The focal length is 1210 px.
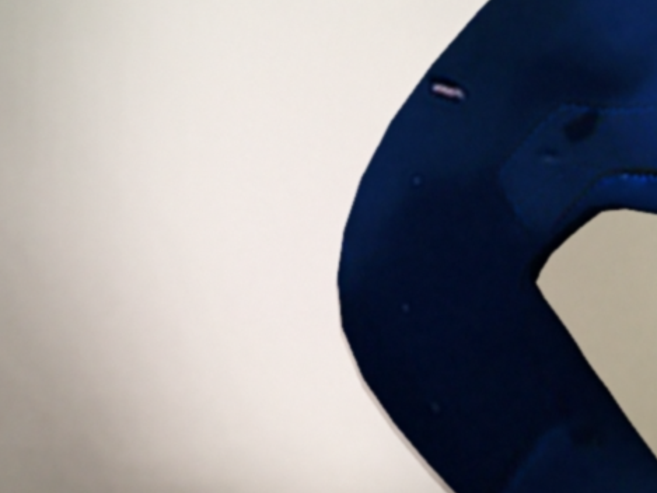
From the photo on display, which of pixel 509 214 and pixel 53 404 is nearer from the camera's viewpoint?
pixel 53 404

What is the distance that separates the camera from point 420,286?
0.311m

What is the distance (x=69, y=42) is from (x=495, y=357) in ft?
0.762

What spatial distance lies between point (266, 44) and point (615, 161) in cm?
22.9

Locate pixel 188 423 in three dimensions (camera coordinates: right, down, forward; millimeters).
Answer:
(-11, 14, 97)

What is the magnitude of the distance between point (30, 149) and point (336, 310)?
25mm

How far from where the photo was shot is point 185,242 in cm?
8.9

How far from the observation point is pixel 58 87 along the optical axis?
84mm

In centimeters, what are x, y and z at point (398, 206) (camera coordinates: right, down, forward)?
(1.8, -1.0, 31.4)

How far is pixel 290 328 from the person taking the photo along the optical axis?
9.2cm

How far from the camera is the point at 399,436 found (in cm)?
9.7

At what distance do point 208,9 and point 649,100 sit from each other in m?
0.233

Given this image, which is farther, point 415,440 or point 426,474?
point 415,440

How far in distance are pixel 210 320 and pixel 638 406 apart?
21.3 cm

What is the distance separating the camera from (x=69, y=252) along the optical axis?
9.0 cm

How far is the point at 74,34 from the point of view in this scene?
0.270 ft

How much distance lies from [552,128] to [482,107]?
1.9cm

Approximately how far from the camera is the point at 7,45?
0.083 metres

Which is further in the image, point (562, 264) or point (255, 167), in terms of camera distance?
point (562, 264)

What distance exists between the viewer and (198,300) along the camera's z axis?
3.60 inches

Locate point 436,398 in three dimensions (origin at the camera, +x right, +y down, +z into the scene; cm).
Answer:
(2.7, 3.9, 30.7)
